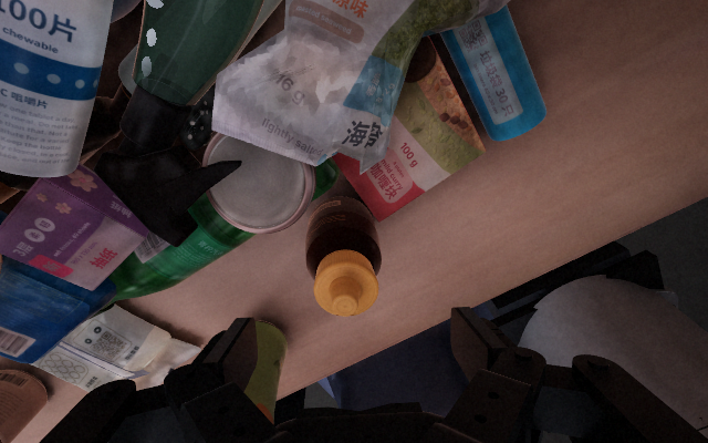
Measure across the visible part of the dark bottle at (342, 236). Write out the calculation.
True size ~ 5.5 cm
Opposite edges: (305, 240), (378, 234)
Apparent size = sqrt((378 - 305)**2 + (240 - 234)**2) = 73 px
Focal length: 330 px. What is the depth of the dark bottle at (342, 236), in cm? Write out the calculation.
Distance = focal length * true size / apparent size = 330 * 5.5 / 73 = 24.9 cm
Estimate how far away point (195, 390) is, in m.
0.090
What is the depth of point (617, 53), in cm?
25.4
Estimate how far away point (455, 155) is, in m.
0.250
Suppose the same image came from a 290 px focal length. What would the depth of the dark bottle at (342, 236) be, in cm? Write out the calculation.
Distance = focal length * true size / apparent size = 290 * 5.5 / 73 = 21.8 cm
